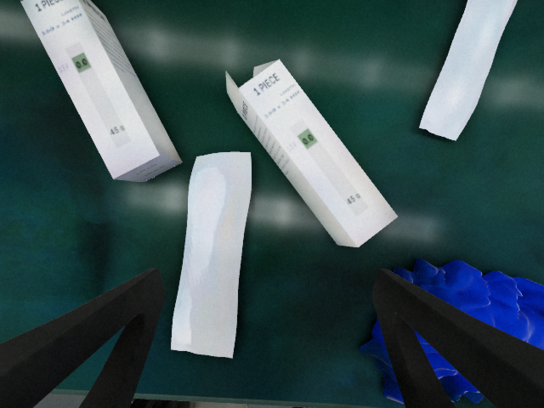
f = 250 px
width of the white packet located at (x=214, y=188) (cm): 5.2
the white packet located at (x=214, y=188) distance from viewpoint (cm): 21.4
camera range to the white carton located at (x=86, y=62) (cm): 19.8
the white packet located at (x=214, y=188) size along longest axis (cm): 18.2
